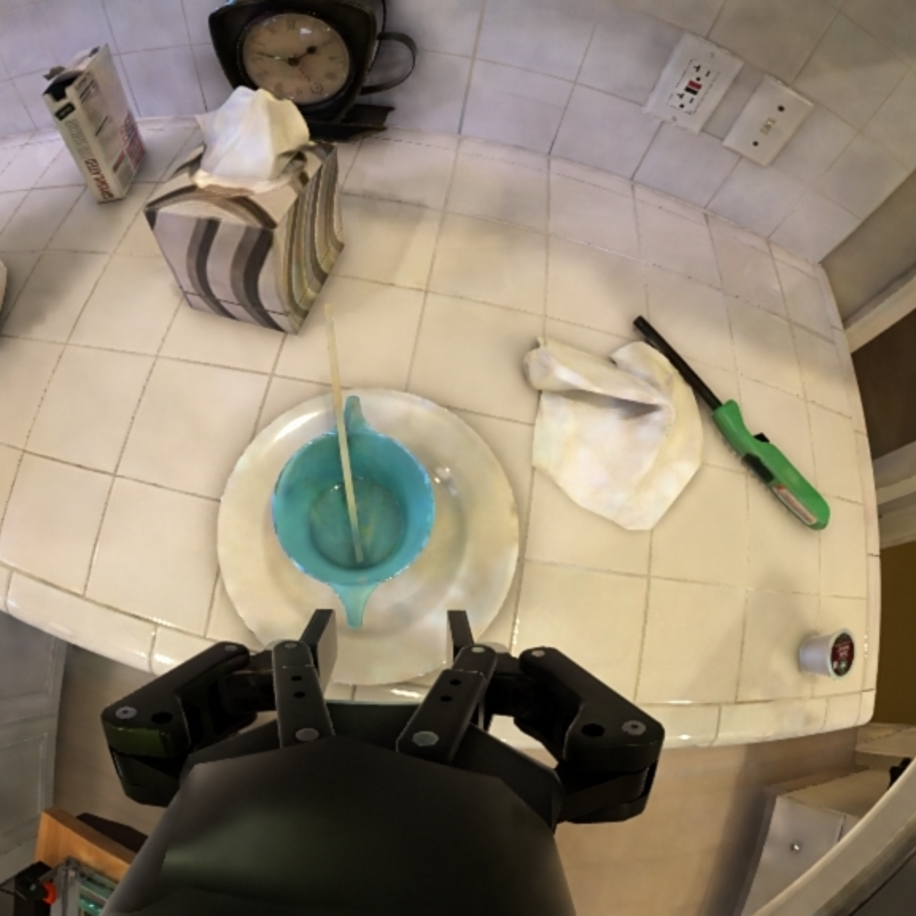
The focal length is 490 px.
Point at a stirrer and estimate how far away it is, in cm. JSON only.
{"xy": [357, 547], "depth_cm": 32.5}
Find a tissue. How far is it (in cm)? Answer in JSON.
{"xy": [261, 121], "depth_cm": 26.4}
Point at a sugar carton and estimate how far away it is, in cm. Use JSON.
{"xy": [96, 116], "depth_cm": 34.4}
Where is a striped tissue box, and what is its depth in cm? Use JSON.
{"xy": [223, 225], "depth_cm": 28.3}
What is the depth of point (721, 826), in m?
1.068
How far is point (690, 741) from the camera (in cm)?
32.4
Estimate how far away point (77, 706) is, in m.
1.041
